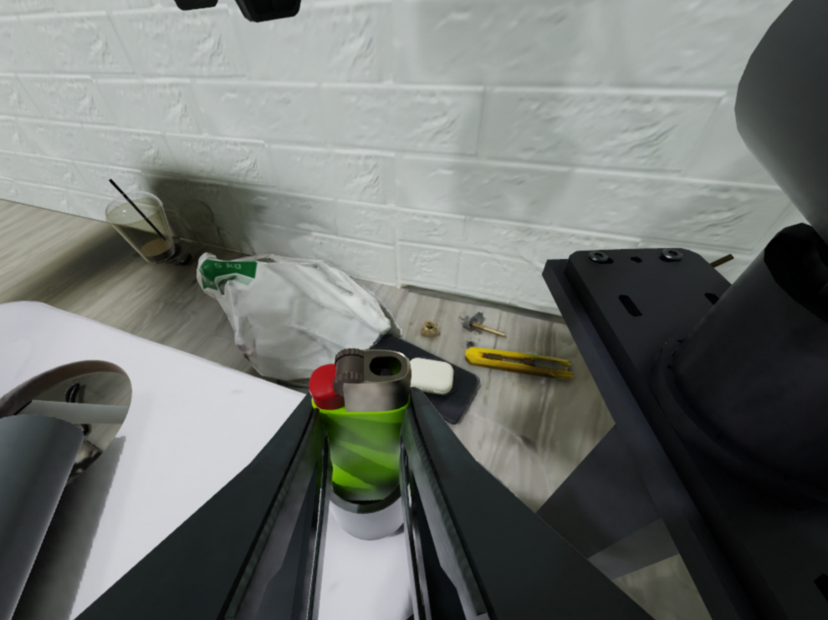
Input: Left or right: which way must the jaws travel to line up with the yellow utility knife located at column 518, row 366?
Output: right
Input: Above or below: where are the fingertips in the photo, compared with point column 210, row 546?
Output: above
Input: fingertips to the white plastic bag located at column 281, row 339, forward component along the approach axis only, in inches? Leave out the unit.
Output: 12.2
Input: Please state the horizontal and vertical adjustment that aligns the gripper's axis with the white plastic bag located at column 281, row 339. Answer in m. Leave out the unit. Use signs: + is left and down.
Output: (0.108, 0.197)
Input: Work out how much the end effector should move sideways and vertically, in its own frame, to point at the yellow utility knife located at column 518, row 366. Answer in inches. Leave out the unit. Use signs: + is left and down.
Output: (-8.0, 9.0)
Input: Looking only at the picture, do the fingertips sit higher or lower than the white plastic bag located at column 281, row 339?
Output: lower
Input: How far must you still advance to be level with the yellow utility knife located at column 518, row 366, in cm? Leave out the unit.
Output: 28.7
